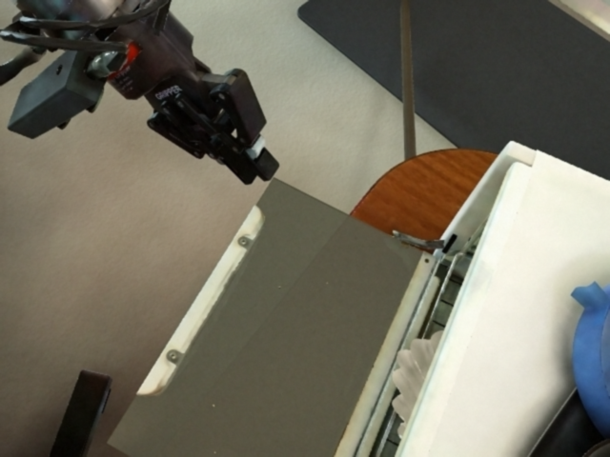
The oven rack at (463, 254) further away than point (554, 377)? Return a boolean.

true

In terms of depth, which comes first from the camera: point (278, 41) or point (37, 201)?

point (37, 201)

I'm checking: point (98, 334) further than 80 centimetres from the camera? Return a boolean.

true

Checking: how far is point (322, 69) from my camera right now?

about 167 centimetres

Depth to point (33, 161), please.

about 145 centimetres

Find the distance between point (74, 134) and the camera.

about 150 centimetres

